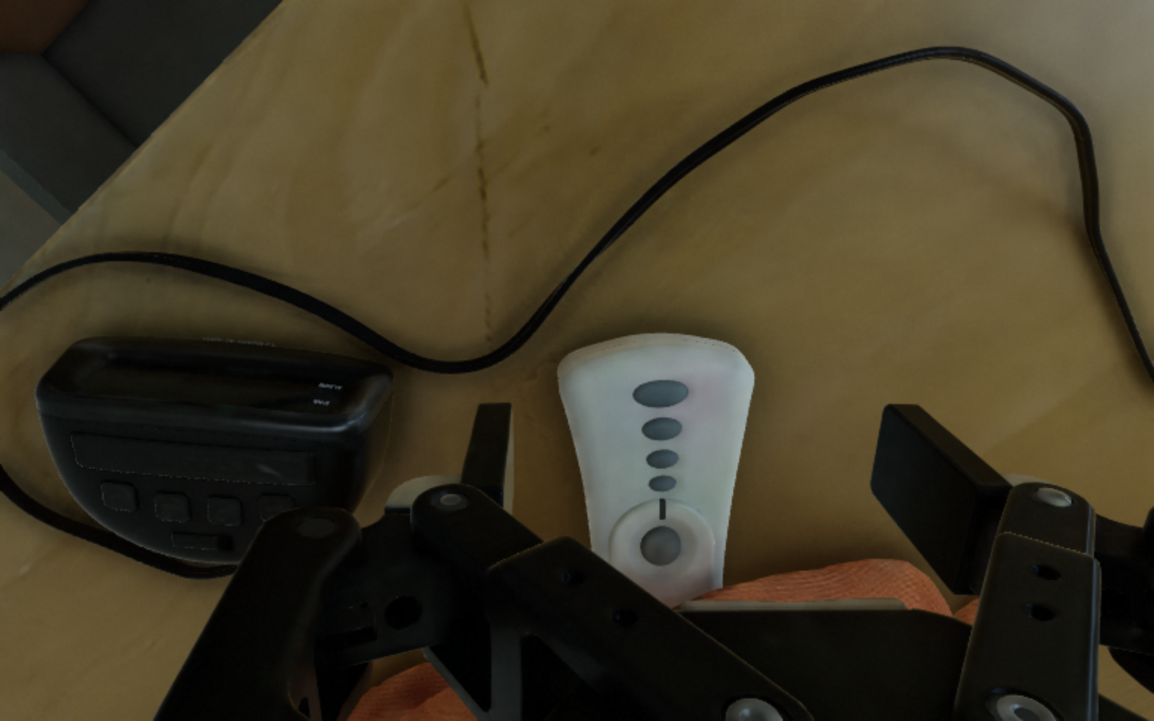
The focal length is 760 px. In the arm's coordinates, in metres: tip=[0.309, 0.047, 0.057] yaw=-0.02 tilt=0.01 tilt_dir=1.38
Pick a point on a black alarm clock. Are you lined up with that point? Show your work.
Black alarm clock: pixel (287, 433)
Going straight down, the gripper lands at: (639, 313)
Offset right in the picture: about -0.106 m
Offset up in the picture: about -0.024 m
Picture right, in the arm's axes = (cos(yaw), sin(yaw)) = (cos(-0.02), sin(-0.02)) = (1.000, -0.020)
Picture up, in the arm's axes = (-sin(yaw), cos(yaw)) = (0.020, 1.000)
Move = offset right * picture right + offset up * picture up = -0.106 * (1.000, -0.020) + (-0.024) * (0.020, 1.000) = (-0.106, -0.022) m
Target = tip + move = (0.309, 0.047) + (-0.106, -0.022) = (0.203, 0.025) m
Length of the move = sqrt((-0.106)^2 + (-0.022)^2) = 0.108 m
Lined up (within 0.02 m)? 0.108 >= 0.02, so no
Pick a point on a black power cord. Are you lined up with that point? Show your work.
Black power cord: pixel (523, 337)
Going straight down, the gripper lands at: (639, 313)
Offset right in the picture: about -0.039 m
Offset up in the picture: about -0.005 m
Picture right, in the arm's axes = (cos(yaw), sin(yaw)) = (cos(-0.02), sin(-0.02)) = (1.000, -0.020)
Picture up, in the arm's axes = (-sin(yaw), cos(yaw)) = (0.020, 1.000)
Move = offset right * picture right + offset up * picture up = -0.039 * (1.000, -0.020) + (-0.005) * (0.020, 1.000) = (-0.039, -0.004) m
Target = tip + move = (0.309, 0.047) + (-0.039, -0.004) = (0.270, 0.043) m
Length of the move = sqrt((-0.039)^2 + (-0.004)^2) = 0.039 m
Lined up (within 0.02 m)? 0.039 >= 0.02, so no
